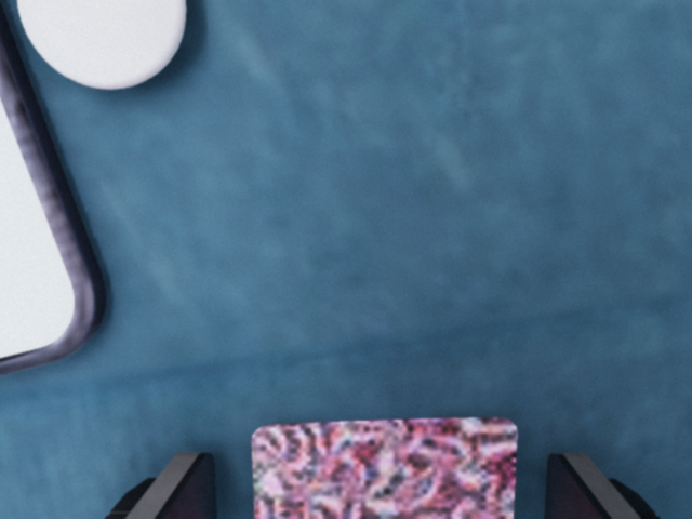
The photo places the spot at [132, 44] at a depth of 83 mm.
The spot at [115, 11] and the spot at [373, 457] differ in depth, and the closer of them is the spot at [115, 11].
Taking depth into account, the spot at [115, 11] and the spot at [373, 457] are 102 mm apart.
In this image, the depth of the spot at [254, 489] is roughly 103 mm.
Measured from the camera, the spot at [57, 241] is 93 mm away.
